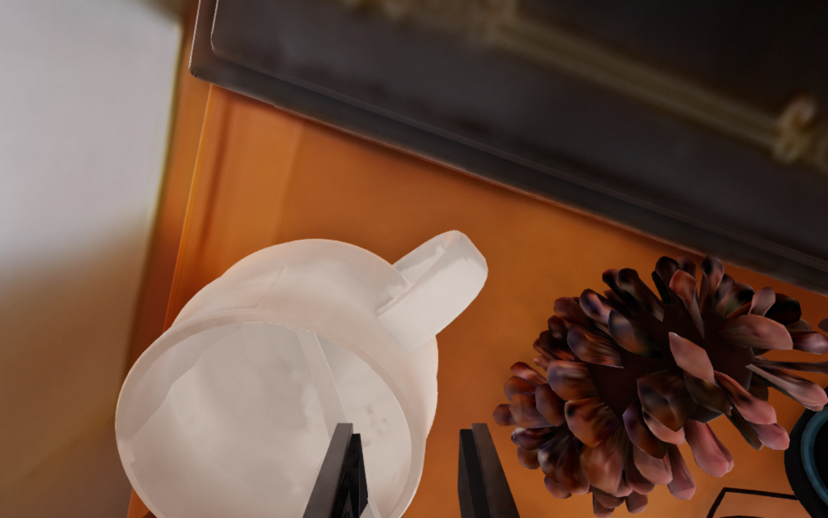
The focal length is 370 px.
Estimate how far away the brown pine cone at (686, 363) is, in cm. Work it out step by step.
Physical size ~ 9.7 cm
Endpoints: (517, 451), (799, 305)
Size in pixels = sqrt((799 - 517)**2 + (451 - 305)**2) = 318 px
Depth = focal length * physical size / size in pixels = 370 * 9.7 / 318 = 11.3 cm
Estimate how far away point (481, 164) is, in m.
0.088
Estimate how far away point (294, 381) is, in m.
0.166
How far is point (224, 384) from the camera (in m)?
0.144
